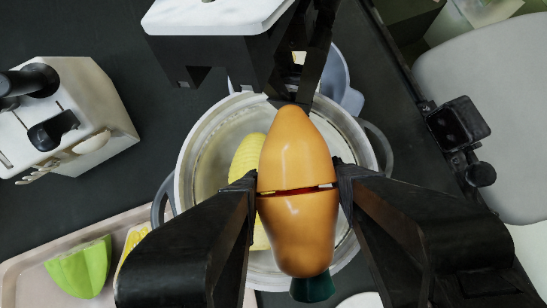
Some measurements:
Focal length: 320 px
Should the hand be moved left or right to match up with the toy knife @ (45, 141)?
left

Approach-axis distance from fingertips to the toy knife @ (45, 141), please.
1.9 inches

